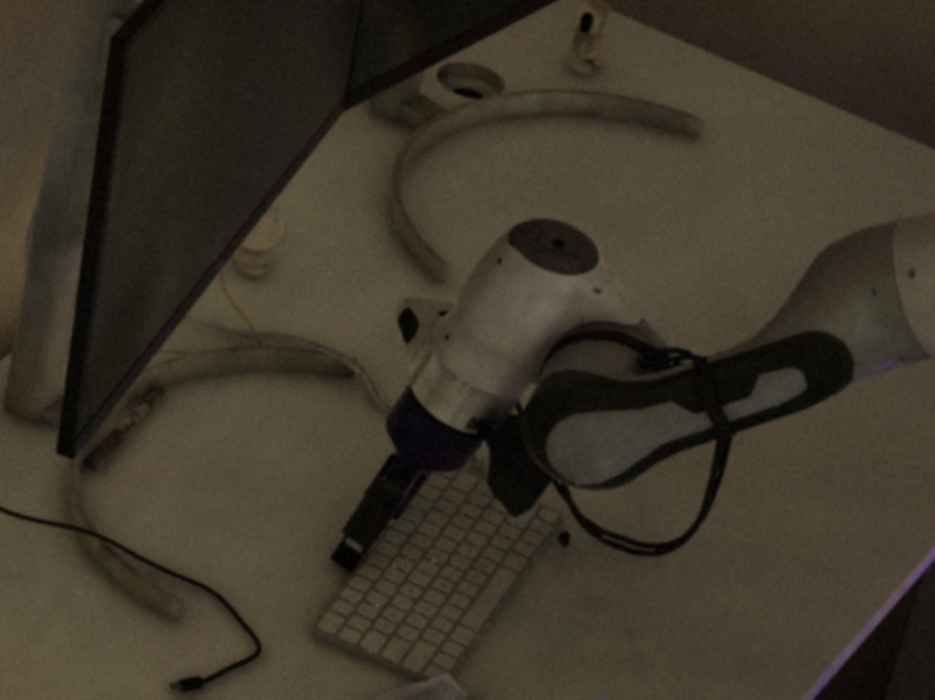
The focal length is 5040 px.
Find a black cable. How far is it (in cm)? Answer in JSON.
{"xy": [184, 685], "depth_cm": 390.5}
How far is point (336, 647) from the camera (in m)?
3.99
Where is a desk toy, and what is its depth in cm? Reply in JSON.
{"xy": [593, 33], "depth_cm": 477.8}
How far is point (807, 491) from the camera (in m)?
4.28
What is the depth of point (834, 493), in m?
4.29
